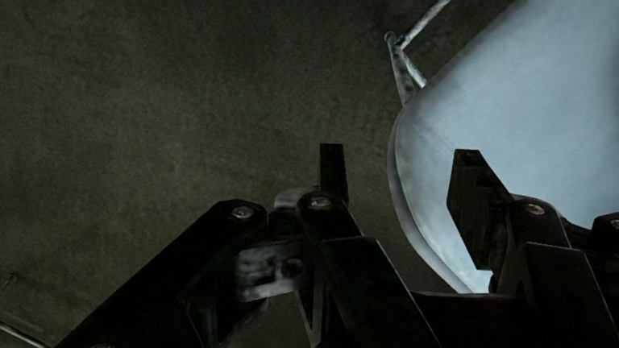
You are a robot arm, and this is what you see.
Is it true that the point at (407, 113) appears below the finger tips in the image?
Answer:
no
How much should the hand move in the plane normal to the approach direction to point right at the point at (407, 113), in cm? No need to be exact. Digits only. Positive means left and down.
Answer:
(-5, 7)
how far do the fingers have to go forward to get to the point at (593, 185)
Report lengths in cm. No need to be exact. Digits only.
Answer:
22
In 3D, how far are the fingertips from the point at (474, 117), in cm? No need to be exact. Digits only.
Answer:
27
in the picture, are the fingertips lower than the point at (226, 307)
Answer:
no
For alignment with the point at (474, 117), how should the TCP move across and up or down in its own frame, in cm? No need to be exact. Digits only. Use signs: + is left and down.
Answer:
(-10, 7)
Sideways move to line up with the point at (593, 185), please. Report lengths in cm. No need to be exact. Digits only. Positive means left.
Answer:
-20
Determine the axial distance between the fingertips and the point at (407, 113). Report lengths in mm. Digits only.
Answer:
255
